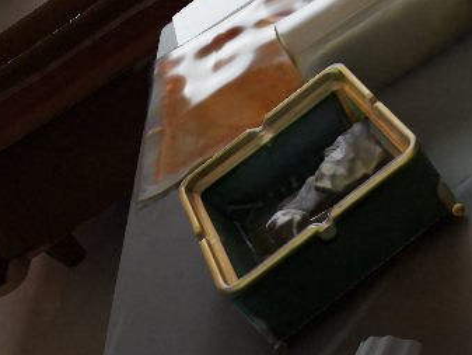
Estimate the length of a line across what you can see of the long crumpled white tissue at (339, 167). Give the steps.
True size ~ 4.1 cm
Edge pixels: (314, 187), (376, 139)
Size in the image = sqrt((376 - 314)**2 + (187 - 139)**2) = 78 px
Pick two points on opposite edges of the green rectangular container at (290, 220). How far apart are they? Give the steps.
True size ~ 11.5 cm
Edge pixels: (214, 281), (409, 129)
Size in the image = sqrt((409 - 214)**2 + (281 - 129)**2) = 247 px
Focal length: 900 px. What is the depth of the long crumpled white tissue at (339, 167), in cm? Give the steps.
Depth = focal length * true size / size in the image = 900 * 4.1 / 78 = 47.3 cm
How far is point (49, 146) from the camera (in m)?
1.386
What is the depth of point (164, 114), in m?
0.674
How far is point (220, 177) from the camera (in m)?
0.501
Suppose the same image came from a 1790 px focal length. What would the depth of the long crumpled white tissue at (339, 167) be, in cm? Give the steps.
Depth = focal length * true size / size in the image = 1790 * 4.1 / 78 = 94.1 cm
